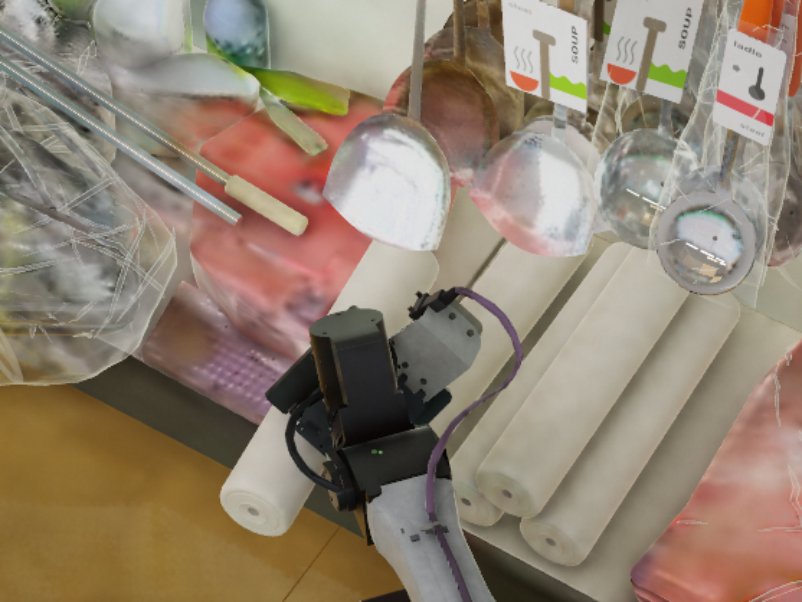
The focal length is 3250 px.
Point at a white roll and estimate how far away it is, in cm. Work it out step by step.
Pixel: (637, 327)
Edges: (551, 364), (612, 405)
Apparent size = √((612 - 551)² + (405 - 364)²) = 73 px
Physical size ≈ 6.2 cm
Depth = focal length × physical size / apparent size = 3250 × 6.2 / 73 = 276.0 cm
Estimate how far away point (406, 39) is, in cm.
284.6
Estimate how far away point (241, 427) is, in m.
2.811
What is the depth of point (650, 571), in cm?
263.3
